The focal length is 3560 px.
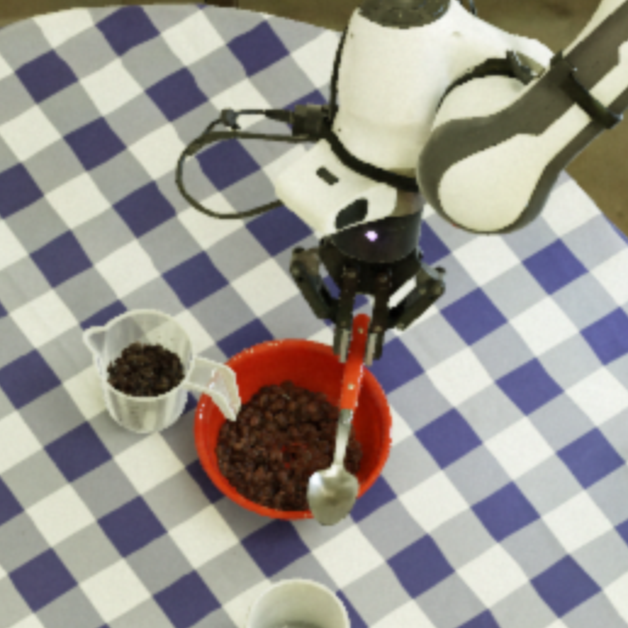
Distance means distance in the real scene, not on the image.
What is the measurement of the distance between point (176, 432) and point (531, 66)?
1.627 feet

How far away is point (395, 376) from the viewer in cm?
302.5

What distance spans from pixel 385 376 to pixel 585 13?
1137mm

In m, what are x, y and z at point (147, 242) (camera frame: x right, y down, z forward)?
(-0.144, -0.062, 3.077)

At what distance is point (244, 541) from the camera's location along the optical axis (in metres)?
2.954

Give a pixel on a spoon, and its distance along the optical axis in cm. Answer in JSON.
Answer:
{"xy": [329, 495], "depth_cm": 287.8}

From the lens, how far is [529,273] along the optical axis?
3.072m

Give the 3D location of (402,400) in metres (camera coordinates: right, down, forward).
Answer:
(0.075, 0.073, 3.015)

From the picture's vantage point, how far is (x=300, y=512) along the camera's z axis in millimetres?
2906

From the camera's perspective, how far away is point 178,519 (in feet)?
9.715

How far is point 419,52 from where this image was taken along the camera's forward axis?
2686 millimetres

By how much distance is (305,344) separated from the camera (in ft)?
9.759

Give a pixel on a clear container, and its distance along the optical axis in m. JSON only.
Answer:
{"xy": [132, 407], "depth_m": 2.935}

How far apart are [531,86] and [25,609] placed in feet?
2.124

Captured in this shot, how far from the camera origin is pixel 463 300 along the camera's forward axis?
10.037ft
